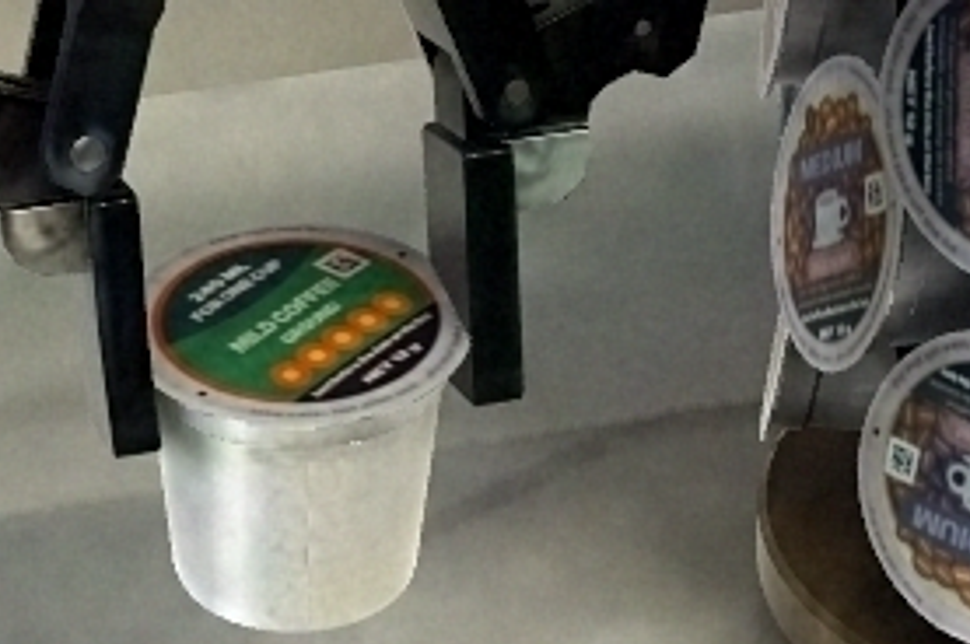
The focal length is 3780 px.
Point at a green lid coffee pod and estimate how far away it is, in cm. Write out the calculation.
Location: (309, 488)
Edge pixels: (297, 224), (334, 629)
Apparent size = sqrt((334 - 297)**2 + (629 - 224)**2) = 407 px
Real size ~ 6.0 cm
Depth = focal length * real size / apparent size = 3780 * 6.0 / 407 = 55.7 cm
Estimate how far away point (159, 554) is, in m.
0.710
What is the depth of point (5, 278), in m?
0.835
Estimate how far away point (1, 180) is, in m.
0.513
